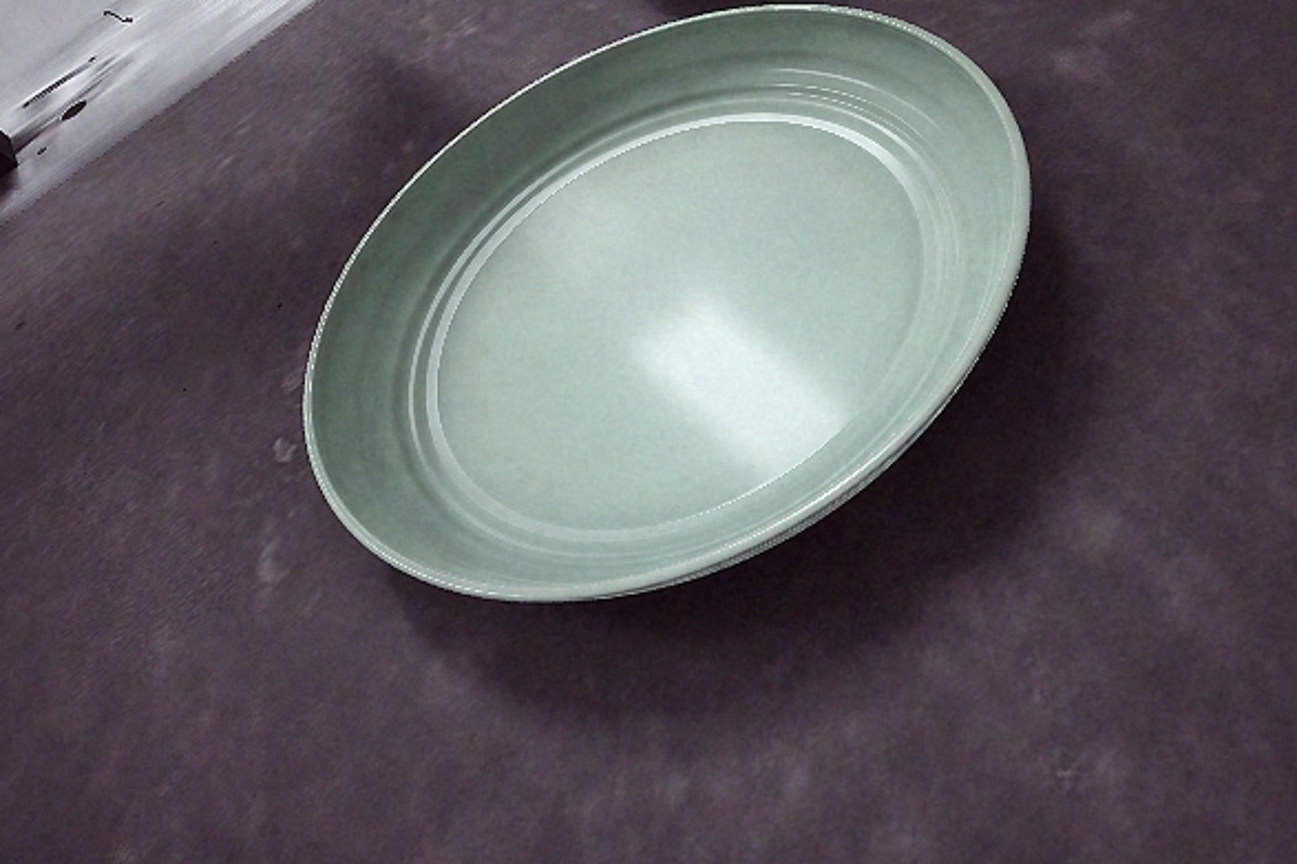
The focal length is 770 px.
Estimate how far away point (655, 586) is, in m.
0.145
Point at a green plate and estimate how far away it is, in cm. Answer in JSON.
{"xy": [723, 290], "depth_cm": 21.4}
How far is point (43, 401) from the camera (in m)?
0.309
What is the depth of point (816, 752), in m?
0.147
